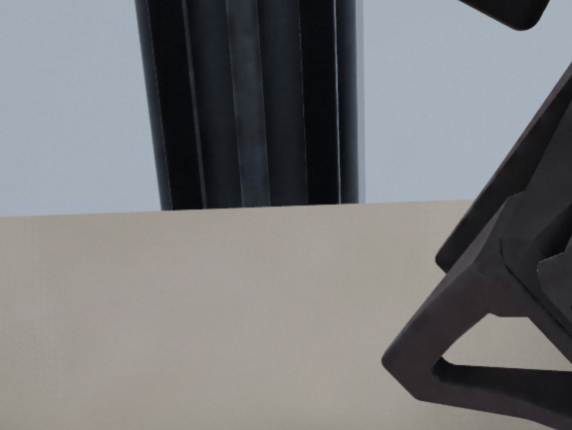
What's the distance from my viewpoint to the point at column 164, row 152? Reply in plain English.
From the look of it, the point at column 164, row 152 is 103.9 centimeters from the camera.
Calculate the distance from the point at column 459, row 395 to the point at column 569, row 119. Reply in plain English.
The actual distance between the point at column 459, row 395 and the point at column 569, row 119 is close to 7.6 centimeters.
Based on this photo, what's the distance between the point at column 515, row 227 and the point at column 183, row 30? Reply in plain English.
The point at column 515, row 227 and the point at column 183, row 30 sit about 54.8 centimeters from each other.
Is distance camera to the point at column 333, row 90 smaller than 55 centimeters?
no
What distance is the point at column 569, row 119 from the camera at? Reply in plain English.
The point at column 569, row 119 lies at roughly 44.3 centimeters from the camera.
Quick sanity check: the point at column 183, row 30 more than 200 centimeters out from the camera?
no
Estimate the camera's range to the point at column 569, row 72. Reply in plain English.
The scene depth at the point at column 569, row 72 is 46.6 centimeters.
